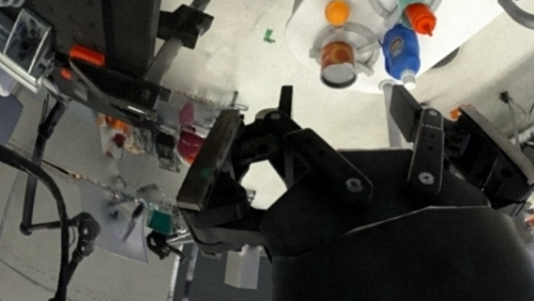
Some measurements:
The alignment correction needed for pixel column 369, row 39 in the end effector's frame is 0.102 m right and 0.032 m down.
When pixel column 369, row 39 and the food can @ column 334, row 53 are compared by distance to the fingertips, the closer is the food can @ column 334, row 53.
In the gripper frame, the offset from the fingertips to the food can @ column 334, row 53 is 0.034 m right, 0.051 m down and 0.271 m forward.
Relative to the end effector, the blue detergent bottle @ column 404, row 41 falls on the right.
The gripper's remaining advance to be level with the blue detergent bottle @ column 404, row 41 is 0.241 m.
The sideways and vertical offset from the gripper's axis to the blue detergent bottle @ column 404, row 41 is 0.146 m right and 0.016 m down.
